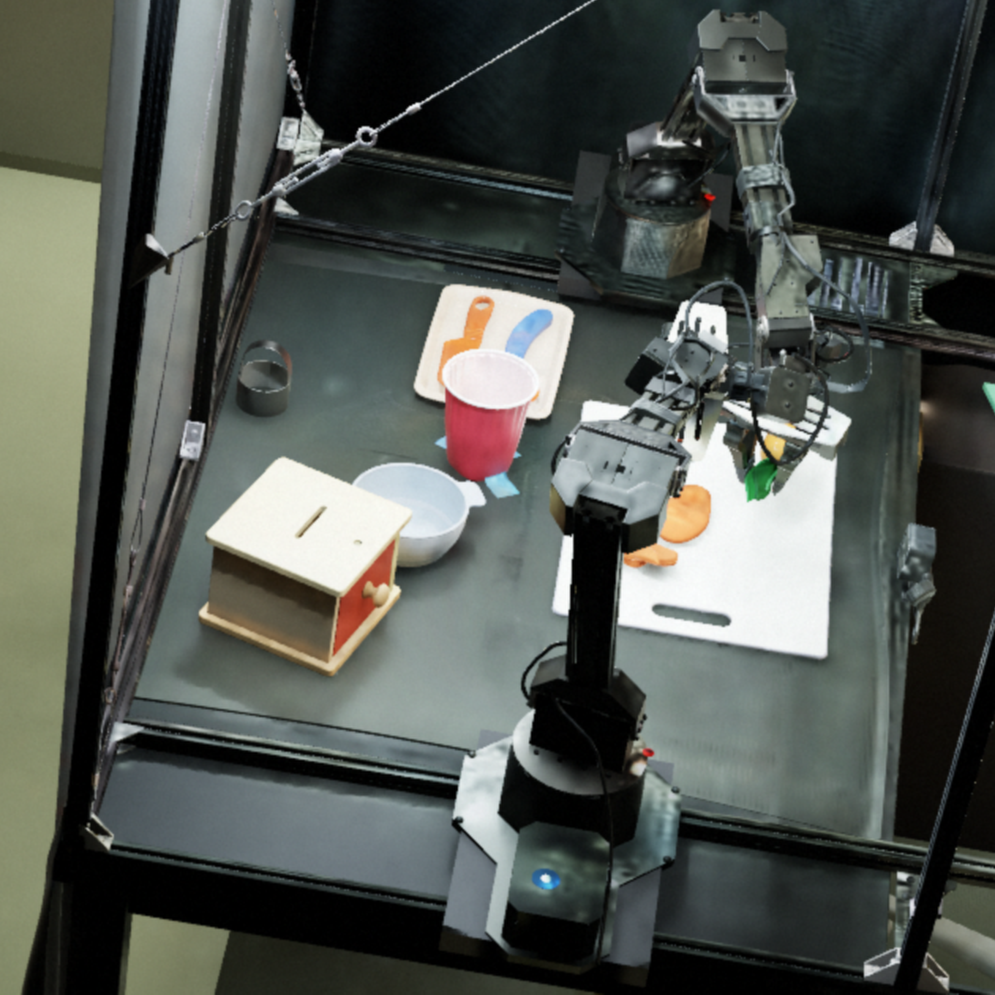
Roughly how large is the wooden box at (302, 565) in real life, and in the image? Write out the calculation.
Actual size ≈ 18.3 cm
Edges: (266, 650), (339, 480)
Apparent size = √((339 - 266)² + (650 - 480)²) = 185 px
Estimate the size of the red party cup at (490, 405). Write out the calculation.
Actual size ≈ 13.2 cm
Edges: (490, 349), (490, 476)
Apparent size = 476 - 349 = 127 px
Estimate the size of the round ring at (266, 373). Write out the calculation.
Actual size ≈ 8.2 cm
Edges: (260, 416), (268, 341)
Apparent size = √((268 - 260)² + (416 - 341)²) = 75 px
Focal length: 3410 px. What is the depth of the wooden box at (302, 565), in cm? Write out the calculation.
Distance from the camera = focal length × actual size / apparent size = 3410 × 18.3 / 185 = 337.3 cm
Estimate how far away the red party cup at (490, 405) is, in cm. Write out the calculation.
Distance from the camera = focal length × actual size / apparent size = 3410 × 13.2 / 127 = 354.4 cm
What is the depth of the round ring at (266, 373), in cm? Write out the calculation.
Distance from the camera = focal length × actual size / apparent size = 3410 × 8.2 / 75 = 372.8 cm
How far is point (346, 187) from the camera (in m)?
3.963
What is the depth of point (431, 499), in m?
3.479
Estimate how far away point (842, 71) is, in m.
3.890
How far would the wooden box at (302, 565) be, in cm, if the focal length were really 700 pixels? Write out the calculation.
Distance from the camera = focal length × actual size / apparent size = 700 × 18.3 / 185 = 69.2 cm
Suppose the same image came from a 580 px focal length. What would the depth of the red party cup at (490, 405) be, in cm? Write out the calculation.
Distance from the camera = focal length × actual size / apparent size = 580 × 13.2 / 127 = 60.3 cm
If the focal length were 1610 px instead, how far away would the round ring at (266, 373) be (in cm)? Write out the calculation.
Distance from the camera = focal length × actual size / apparent size = 1610 × 8.2 / 75 = 176.0 cm
